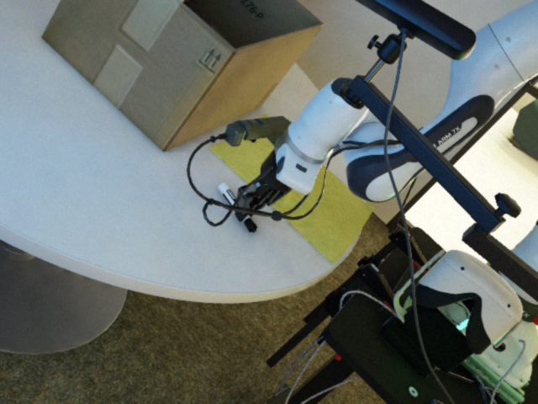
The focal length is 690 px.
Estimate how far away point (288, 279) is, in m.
1.293
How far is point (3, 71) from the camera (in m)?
1.276
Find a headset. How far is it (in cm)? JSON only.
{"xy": [488, 291], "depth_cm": 115.2}
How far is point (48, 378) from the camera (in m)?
1.732
